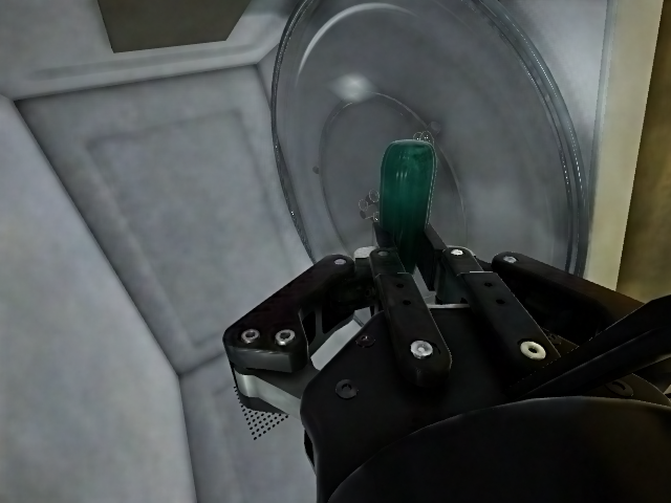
Along the camera's viewing axis, the point at column 276, row 398 is 8.2 cm out.
The distance of the point at column 281, row 297 from the toy zucchini seen at column 409, row 211 is about 7.5 cm.
The range from the camera to the toy zucchini seen at column 409, row 211 is 14.1 cm.
